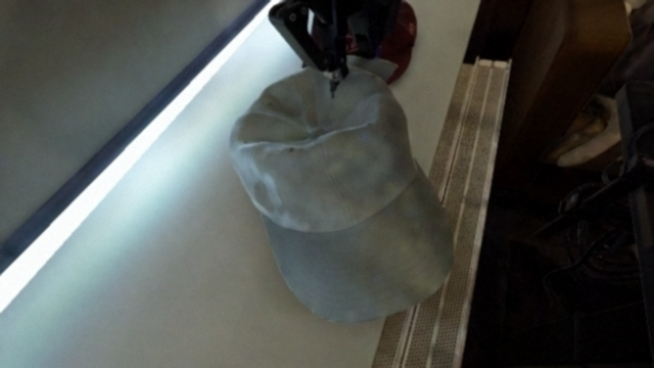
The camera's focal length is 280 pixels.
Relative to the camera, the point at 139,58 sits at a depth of 37.6cm.
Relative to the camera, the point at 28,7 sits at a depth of 27.4cm.
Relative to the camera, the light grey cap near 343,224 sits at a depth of 24.4cm.
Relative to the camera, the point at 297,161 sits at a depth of 22.7cm.
